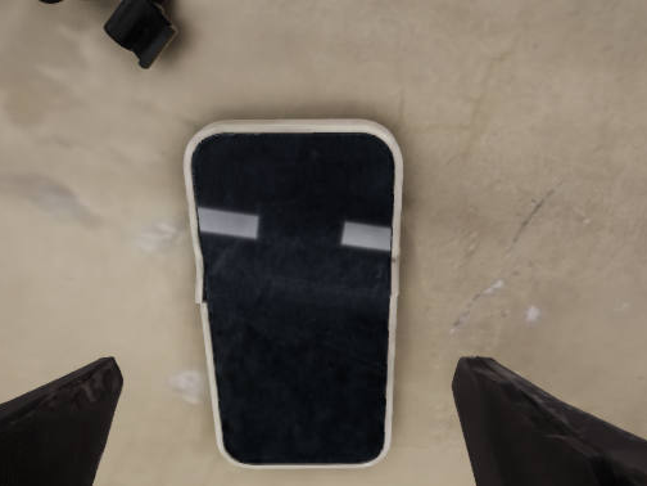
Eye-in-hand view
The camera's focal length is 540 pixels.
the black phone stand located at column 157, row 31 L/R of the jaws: left
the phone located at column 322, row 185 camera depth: 7.4 inches
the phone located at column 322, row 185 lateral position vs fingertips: right 0.2 inches
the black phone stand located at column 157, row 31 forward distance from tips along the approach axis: 3.4 inches
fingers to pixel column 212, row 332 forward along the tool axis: 1.7 inches
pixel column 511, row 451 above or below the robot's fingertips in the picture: below
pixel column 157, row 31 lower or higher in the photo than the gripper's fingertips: higher
